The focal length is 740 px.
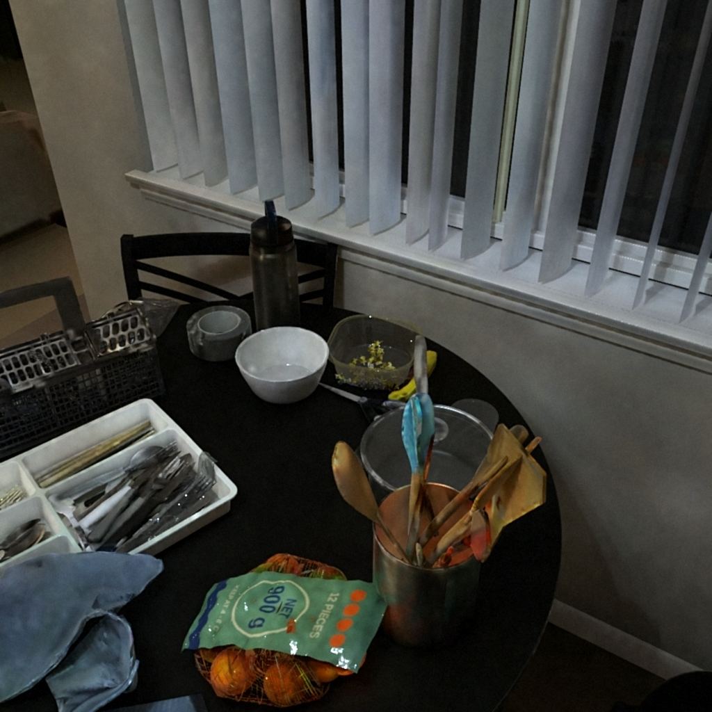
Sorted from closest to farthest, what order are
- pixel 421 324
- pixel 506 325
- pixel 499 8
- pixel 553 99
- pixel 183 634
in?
pixel 183 634, pixel 499 8, pixel 553 99, pixel 506 325, pixel 421 324

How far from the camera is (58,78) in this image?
1782 millimetres

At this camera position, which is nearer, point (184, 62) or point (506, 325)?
point (506, 325)

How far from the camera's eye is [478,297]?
4.643ft

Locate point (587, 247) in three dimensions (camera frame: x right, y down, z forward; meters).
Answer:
(0.426, -0.199, 1.368)

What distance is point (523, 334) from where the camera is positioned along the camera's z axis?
4.648 ft

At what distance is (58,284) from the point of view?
1.173m

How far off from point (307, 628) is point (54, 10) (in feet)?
4.906

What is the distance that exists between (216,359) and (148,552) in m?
0.463

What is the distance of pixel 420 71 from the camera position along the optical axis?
1.278 metres

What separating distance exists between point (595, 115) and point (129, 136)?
1074 mm

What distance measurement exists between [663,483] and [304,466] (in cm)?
71.1

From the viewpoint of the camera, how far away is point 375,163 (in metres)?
1.414

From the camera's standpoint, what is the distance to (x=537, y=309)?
135.5 cm

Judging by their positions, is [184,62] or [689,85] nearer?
[689,85]

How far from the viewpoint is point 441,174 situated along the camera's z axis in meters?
1.365

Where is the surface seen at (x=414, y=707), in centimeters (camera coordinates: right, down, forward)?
(6.8, 40.6, 85.8)
